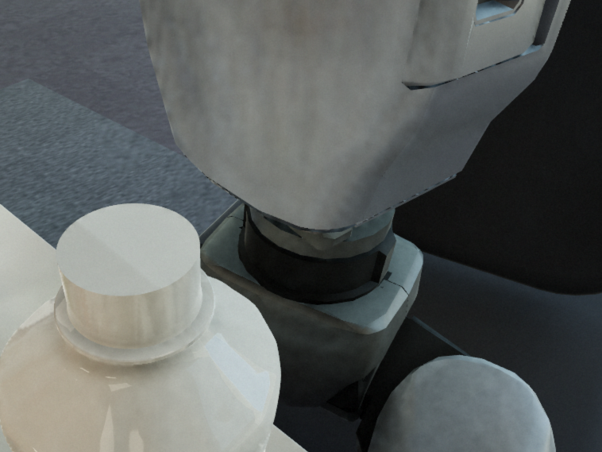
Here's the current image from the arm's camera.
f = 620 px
What's the distance from my viewpoint to pixel column 251, row 160? No need to be exact.

~0.28 m

What's the distance from my viewpoint to the bottle @ column 185, row 354? No need to be exact.

~0.12 m

What's the distance from my viewpoint to pixel column 559, row 67? No need to be exact.

~0.54 m

What's the distance from my viewpoint to pixel column 17, row 155? No need to be exact.

~1.92 m

